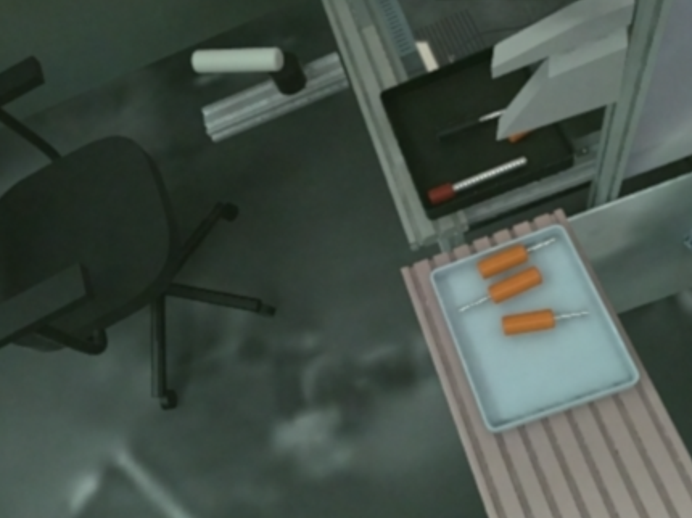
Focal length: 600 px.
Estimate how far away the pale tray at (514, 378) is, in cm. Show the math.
Physical size: about 23.0 cm
Edge pixels: (503, 244), (566, 410)
Apparent size = sqrt((566 - 503)^2 + (410 - 244)^2) = 178 px
Distance from the camera = focal length * physical size / apparent size = 600 * 23.0 / 178 = 77.5 cm
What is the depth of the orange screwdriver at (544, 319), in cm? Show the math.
Physical size: about 10.9 cm
Edge pixels: (502, 326), (588, 312)
Apparent size = sqrt((588 - 502)^2 + (326 - 312)^2) = 87 px
Distance from the camera = focal length * physical size / apparent size = 600 * 10.9 / 87 = 75.2 cm
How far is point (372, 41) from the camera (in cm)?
103.5
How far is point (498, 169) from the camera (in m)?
0.849
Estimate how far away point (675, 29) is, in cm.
61.3
